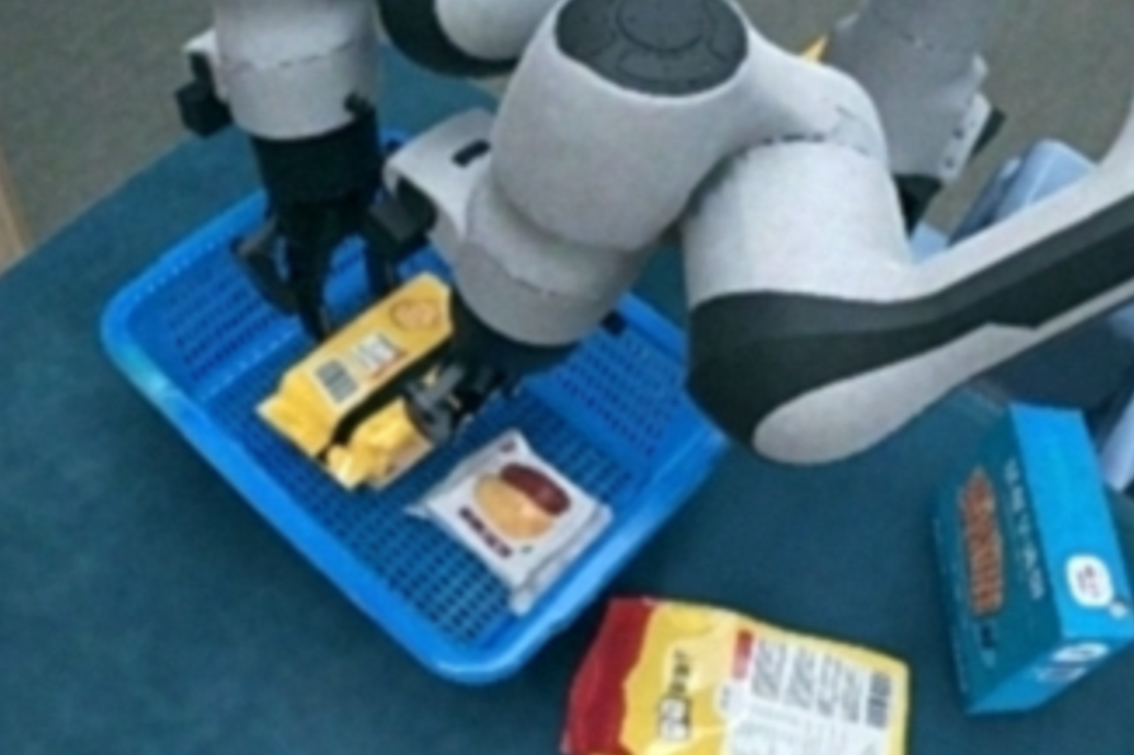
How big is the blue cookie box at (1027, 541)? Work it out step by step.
Physical size ~ 18.6 cm
Edge pixels: (1005, 410), (1054, 691)
Size in pixels = sqrt((1054 - 1005)**2 + (691 - 410)**2) = 285 px
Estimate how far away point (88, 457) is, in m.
0.636
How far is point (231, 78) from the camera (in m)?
0.497
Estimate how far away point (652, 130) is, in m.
0.368
